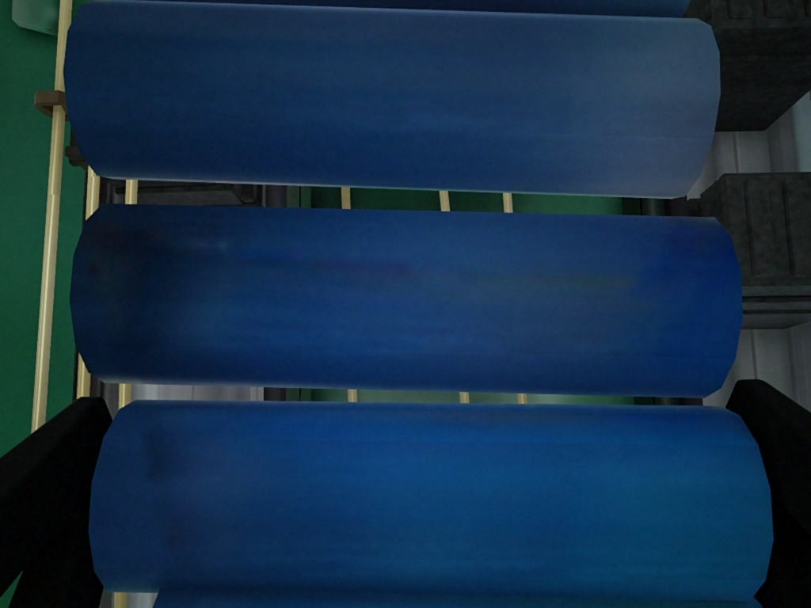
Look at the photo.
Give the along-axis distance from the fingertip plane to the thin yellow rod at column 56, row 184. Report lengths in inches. 3.3 in
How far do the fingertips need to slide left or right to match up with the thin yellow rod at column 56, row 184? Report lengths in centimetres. 8.5 cm to the left
